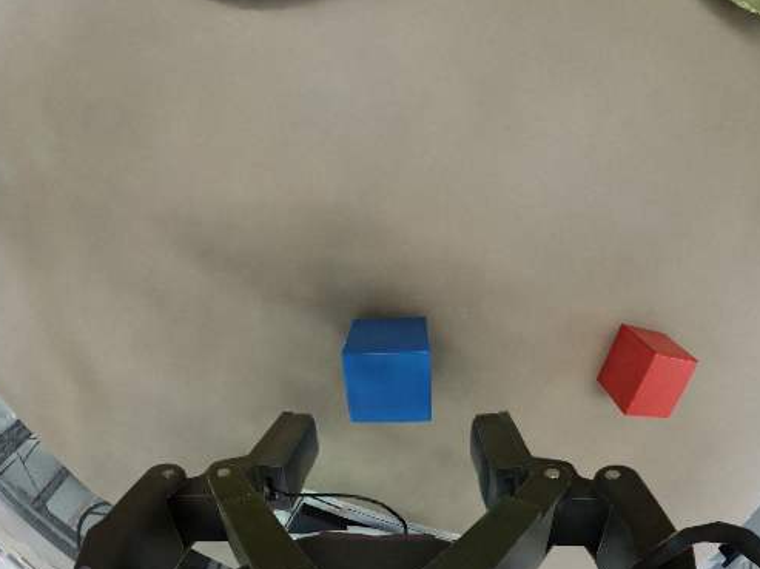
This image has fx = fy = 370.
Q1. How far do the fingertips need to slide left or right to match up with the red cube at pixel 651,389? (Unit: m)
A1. 0.170 m to the right

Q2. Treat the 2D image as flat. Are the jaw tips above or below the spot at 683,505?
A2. Above

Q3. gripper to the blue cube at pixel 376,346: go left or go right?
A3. Left

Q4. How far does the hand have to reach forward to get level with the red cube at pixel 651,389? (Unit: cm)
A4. About 4.2 cm

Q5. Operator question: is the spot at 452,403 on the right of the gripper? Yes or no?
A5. Yes

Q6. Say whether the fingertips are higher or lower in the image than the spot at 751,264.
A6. Lower

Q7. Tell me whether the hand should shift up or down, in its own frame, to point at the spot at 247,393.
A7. Down

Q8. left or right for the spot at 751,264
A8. Right

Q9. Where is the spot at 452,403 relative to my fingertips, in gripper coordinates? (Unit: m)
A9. 0.038 m to the right, 0.029 m down, 0.096 m forward

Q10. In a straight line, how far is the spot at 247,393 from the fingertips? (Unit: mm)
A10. About 153 mm

